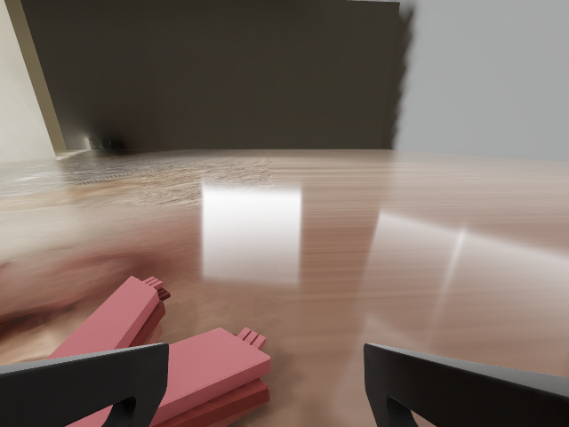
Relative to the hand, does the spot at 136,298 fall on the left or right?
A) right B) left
B)
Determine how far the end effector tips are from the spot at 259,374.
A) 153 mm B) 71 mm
B)
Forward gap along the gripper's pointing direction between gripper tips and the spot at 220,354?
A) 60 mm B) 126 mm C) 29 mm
A)
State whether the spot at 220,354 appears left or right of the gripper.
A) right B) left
B)
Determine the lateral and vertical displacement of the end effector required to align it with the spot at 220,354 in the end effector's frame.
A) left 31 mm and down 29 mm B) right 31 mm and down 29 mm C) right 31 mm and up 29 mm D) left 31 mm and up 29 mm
A)
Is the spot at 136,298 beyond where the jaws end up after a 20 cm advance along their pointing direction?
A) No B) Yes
A)
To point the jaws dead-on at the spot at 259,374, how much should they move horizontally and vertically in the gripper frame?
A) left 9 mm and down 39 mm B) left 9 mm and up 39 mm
A)
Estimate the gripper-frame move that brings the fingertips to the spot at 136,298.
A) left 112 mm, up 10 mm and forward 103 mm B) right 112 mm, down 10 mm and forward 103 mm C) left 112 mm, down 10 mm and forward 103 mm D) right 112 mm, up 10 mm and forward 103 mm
C)
